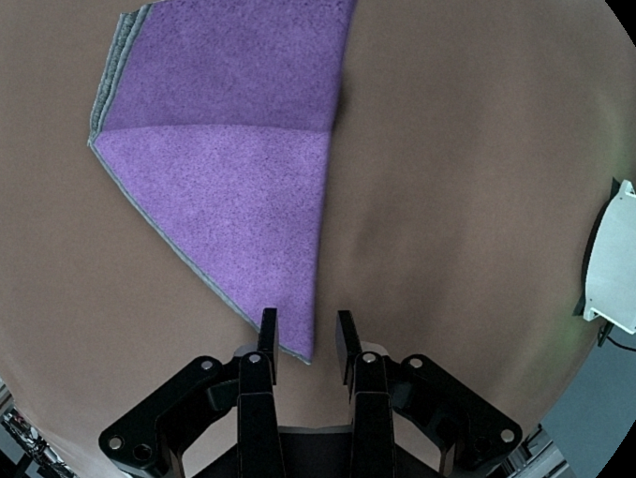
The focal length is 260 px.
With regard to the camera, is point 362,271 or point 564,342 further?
point 564,342

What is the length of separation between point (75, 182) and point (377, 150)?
0.733 feet

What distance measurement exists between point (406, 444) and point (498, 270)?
247 millimetres

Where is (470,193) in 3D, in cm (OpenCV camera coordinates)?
(11.0, -3.2, 16.5)

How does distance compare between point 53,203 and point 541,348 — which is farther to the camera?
point 541,348

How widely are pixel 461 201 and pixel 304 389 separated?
195 mm

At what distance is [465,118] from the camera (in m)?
0.15

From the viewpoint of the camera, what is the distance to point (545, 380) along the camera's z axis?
0.25 metres

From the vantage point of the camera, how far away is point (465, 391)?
7.4 cm

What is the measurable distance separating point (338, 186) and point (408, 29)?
121mm

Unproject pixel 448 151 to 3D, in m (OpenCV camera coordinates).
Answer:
(0.088, -0.058, 0.155)

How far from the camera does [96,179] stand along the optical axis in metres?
0.14

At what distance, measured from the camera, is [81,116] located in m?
0.12

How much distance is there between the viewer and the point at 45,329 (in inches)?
6.79

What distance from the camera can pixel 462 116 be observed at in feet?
0.49

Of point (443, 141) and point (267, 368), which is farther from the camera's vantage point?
point (443, 141)

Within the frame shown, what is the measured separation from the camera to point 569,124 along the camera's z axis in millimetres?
152
